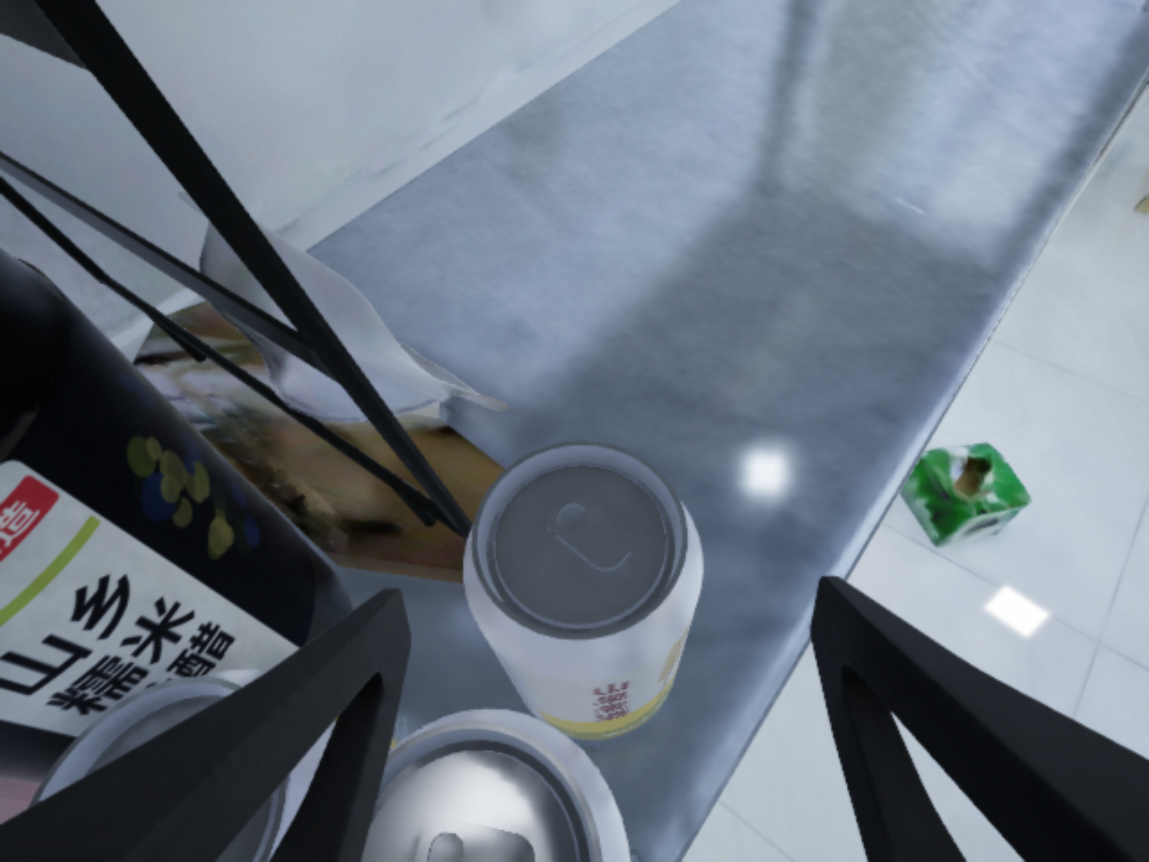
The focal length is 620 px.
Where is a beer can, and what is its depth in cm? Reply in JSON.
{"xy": [618, 557], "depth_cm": 15.7}
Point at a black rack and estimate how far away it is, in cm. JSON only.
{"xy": [99, 40], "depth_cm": 7.5}
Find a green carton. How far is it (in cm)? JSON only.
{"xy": [970, 498], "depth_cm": 146.7}
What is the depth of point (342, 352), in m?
0.130
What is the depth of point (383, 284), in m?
0.393
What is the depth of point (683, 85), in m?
0.511
